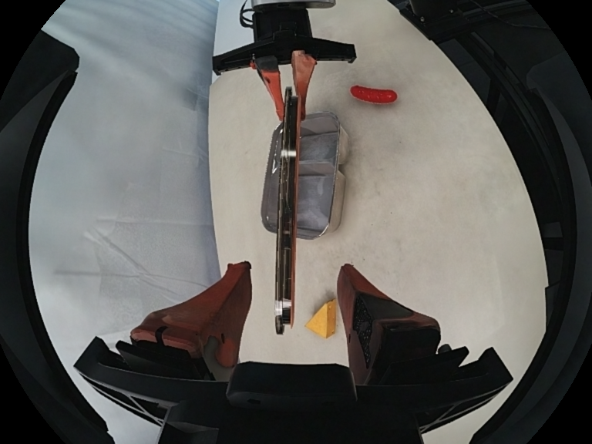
the yellow cheese @ (327, 317)/the dark clear lid @ (290, 184) closer to camera: dark clear lid
the red sausage @ (375, 98) distance from lens (millimeters): 324
the spot at pixel (188, 390) camera range (millimeters): 35
depth reading for the spot at pixel (250, 189) (millimeters): 534
the spot at pixel (304, 198)/the spot at pixel (390, 198) closer to camera: spot at pixel (390, 198)
camera range to the spot at pixel (406, 146) (millimeters): 314
the spot at pixel (424, 31) depth value (millimeters): 265
the spot at pixel (403, 25) depth (from camera) (millimeters): 299
